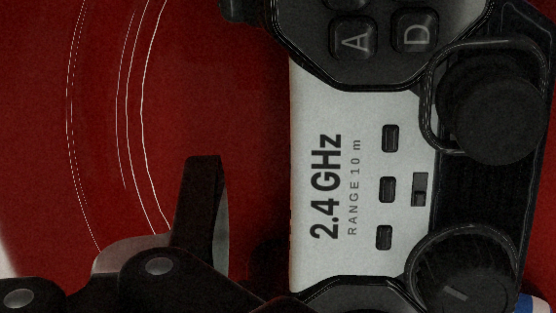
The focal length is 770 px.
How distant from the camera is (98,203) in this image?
0.666ft

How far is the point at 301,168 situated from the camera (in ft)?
0.555

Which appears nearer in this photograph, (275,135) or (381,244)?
(381,244)

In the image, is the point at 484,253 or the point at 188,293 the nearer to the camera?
the point at 188,293

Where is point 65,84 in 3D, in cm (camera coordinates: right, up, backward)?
(-5.1, 1.7, -18.6)

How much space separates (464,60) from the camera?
0.510ft

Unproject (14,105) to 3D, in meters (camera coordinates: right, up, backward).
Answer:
(-0.062, 0.012, -0.184)

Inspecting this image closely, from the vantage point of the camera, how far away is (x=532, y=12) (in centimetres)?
15.5

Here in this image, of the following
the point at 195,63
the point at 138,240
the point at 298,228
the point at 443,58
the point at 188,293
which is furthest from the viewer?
the point at 195,63

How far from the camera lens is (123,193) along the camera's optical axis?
207 millimetres

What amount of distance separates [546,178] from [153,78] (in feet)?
0.361

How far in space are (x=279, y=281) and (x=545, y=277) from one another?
0.086 metres

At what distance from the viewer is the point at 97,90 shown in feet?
0.632

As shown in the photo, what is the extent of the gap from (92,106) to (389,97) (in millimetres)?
77

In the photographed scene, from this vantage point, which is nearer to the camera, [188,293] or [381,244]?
[188,293]

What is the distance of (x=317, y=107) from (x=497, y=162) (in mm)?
39

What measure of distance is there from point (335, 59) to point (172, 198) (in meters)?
0.076

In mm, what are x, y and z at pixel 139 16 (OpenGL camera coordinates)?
(-34, 34, -189)

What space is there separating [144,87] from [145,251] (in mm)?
92

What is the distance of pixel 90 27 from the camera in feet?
0.600

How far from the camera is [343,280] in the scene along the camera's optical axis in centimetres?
18.0

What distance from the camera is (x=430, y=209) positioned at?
0.172 meters

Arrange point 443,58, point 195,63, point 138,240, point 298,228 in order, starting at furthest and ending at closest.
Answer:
point 195,63
point 298,228
point 443,58
point 138,240
